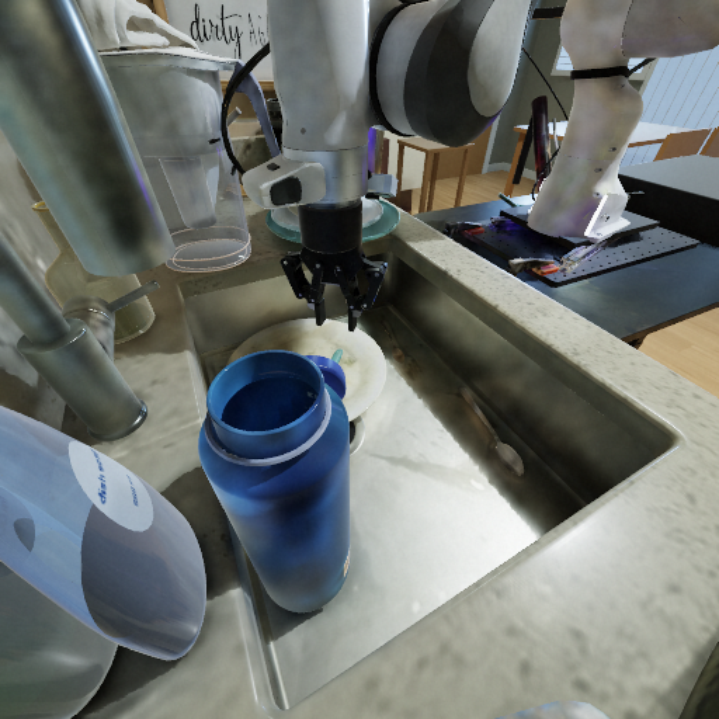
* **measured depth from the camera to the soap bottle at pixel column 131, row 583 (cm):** 15.1
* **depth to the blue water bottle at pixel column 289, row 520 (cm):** 20.4
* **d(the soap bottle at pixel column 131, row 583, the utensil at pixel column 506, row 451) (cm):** 45.1
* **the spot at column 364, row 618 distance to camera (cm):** 33.7
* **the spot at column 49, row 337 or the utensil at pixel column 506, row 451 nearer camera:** spot at column 49, row 337
